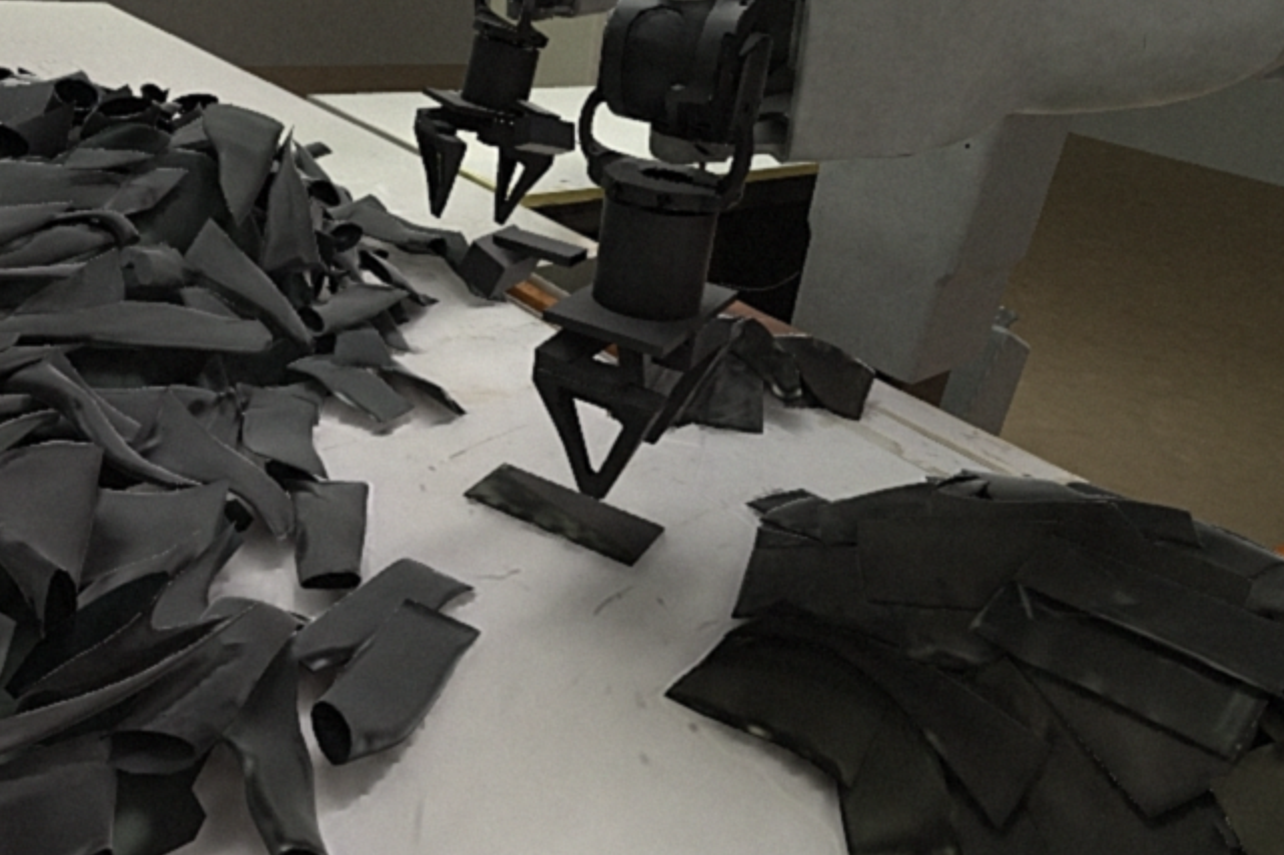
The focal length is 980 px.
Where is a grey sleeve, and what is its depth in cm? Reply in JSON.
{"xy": [425, 661], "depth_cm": 45.7}
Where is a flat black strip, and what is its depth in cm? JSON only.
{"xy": [541, 497], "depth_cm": 60.0}
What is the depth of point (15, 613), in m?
0.416
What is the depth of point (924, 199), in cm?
96.1
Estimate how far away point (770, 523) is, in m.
0.582
